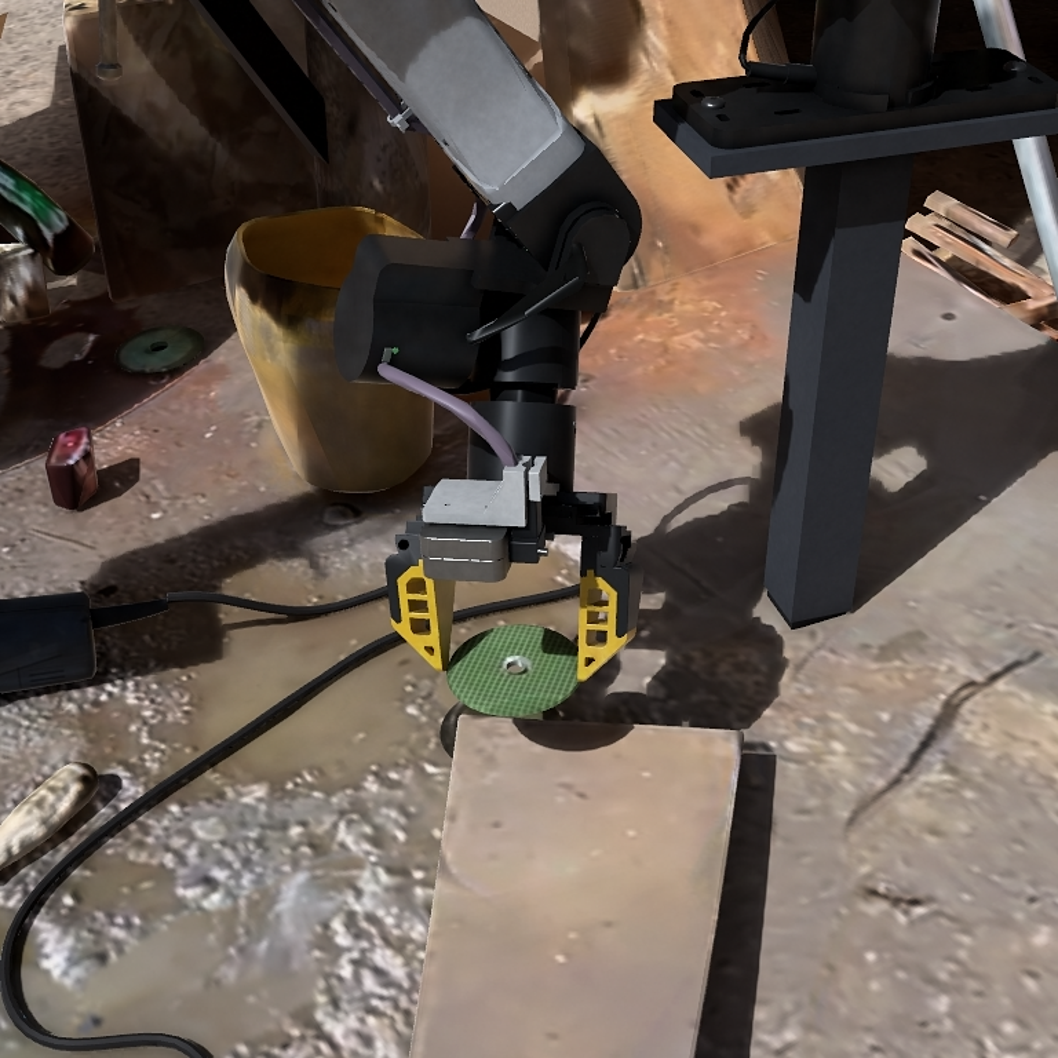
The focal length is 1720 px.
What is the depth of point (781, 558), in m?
1.07
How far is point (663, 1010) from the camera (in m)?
0.80
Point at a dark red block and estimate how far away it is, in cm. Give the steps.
Location: (72, 466)
Edge pixels: (66, 431), (74, 509)
Span in pixels = sqrt((74 - 66)^2 + (509 - 431)^2) = 78 px
Actual span ≈ 5.7 cm
Depth = focal length * actual span / span in pixels = 1720 * 5.7 / 78 = 125.7 cm
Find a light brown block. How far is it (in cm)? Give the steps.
Location: (590, 933)
Edge pixels: (436, 873), (719, 915)
Span in pixels = sqrt((719 - 436)^2 + (915 - 873)^2) = 286 px
Actual span ≈ 14.3 cm
Depth = focal length * actual span / span in pixels = 1720 * 14.3 / 286 = 86.0 cm
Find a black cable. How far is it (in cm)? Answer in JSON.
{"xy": [328, 674], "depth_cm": 108.1}
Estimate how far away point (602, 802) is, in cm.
91.4
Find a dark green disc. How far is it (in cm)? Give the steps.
Location: (190, 346)
Edge pixels: (114, 359), (203, 341)
Span in pixels = sqrt((203 - 114)^2 + (359 - 341)^2) = 91 px
Actual span ≈ 7.4 cm
Depth = focal length * actual span / span in pixels = 1720 * 7.4 / 91 = 139.9 cm
